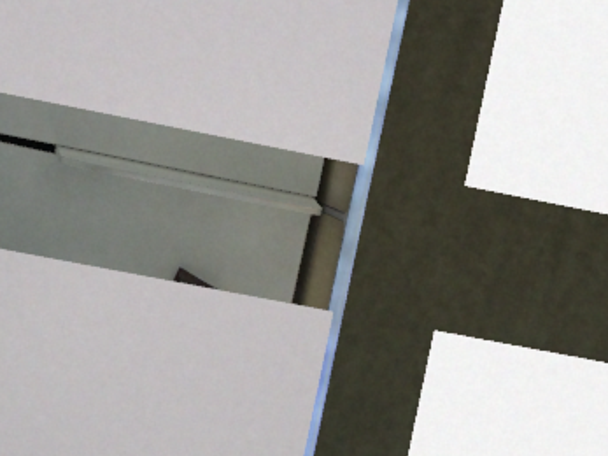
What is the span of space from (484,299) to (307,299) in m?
0.980

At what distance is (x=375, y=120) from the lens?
4.152 meters

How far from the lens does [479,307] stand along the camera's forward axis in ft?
17.340

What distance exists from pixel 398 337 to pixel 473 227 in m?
0.338

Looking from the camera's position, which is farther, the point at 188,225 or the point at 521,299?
the point at 521,299

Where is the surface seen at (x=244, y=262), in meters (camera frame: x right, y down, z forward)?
(-0.127, 0.073, 4.414)

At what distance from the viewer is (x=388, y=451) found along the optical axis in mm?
5282

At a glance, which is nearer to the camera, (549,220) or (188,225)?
(188,225)

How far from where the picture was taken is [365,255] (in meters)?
5.225

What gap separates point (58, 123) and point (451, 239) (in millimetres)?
1308

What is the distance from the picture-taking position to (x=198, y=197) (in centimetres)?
438.5

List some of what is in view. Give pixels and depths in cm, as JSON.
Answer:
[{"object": "white desk divider", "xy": [246, 188], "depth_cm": 432.1}]

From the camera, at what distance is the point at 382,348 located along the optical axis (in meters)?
5.255

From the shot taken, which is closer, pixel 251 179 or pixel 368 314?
pixel 251 179

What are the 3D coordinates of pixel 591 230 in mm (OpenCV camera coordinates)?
(732, 7, 5314)

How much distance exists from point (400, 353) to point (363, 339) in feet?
0.335

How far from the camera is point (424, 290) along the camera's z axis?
5.258 metres

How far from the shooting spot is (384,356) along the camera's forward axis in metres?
5.258
